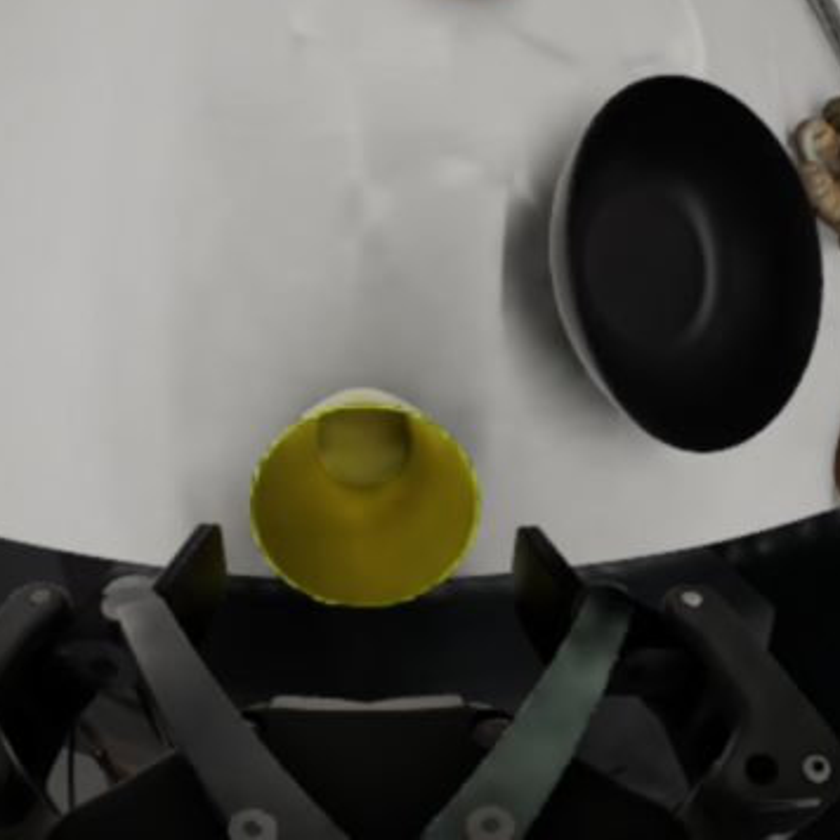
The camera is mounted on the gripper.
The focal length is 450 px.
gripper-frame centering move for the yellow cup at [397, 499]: 1.5 cm to the right; 2.0 cm down
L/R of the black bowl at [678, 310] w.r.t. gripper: right
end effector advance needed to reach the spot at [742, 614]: 6.9 cm
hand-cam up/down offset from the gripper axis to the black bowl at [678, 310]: 7.4 cm up
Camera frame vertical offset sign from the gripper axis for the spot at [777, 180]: up
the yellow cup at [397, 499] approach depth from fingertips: 7.3 cm
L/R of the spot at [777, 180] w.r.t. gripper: right
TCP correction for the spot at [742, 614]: 28.5 cm to the right; 14.1 cm down
